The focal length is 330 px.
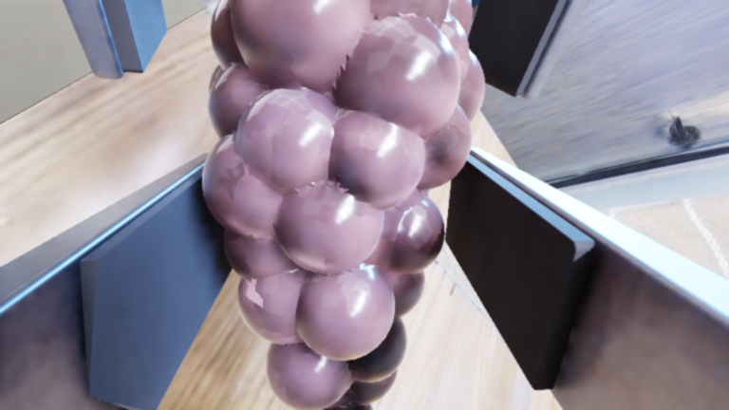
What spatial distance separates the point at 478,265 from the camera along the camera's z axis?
0.248 ft

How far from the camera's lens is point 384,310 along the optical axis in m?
0.062

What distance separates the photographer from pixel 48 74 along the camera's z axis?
2.737ft

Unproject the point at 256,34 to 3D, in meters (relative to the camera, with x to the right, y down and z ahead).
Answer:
(-0.016, -0.025, 0.049)

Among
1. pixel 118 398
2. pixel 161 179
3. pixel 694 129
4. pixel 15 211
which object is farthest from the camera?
pixel 694 129

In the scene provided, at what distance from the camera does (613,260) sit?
0.134 feet

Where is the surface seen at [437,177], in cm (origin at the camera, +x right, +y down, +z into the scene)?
(1.4, -0.5, 6.4)

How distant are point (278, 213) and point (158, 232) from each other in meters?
0.019

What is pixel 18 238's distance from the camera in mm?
140

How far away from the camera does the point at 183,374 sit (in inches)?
6.61

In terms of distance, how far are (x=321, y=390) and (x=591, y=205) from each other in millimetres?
2008

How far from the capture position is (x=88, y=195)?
15.7cm

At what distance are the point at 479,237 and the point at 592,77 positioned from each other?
68.25 inches

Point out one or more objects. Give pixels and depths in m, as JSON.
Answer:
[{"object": "purple toy grapes", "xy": [312, 247], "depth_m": 0.054}]

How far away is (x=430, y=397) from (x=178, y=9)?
1.316 meters

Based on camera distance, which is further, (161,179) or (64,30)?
(64,30)

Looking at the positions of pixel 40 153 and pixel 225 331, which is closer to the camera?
pixel 40 153

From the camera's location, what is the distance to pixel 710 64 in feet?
3.978
